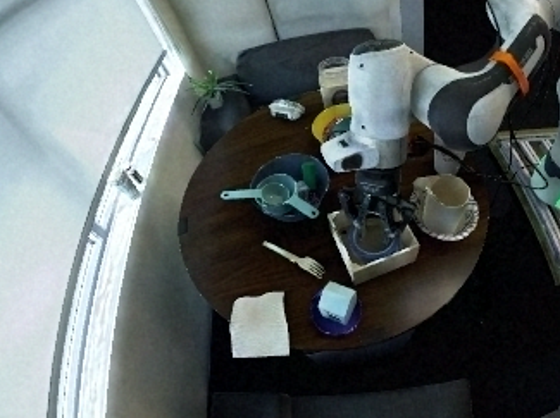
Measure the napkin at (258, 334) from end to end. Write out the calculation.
True span ≈ 11.5 cm
Edge pixels: (255, 297), (261, 355)
Span in the image = √((261 - 255)² + (355 - 297)²) = 58 px
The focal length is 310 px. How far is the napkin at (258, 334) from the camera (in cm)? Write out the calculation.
Depth = focal length · true span / span in the image = 310 · 11.5 / 58 = 61.5 cm
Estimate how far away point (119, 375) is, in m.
0.888
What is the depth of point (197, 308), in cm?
151.6
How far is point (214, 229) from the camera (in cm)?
73.4
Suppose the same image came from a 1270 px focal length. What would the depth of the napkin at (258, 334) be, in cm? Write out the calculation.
Depth = focal length · true span / span in the image = 1270 · 11.5 / 58 = 251.8 cm
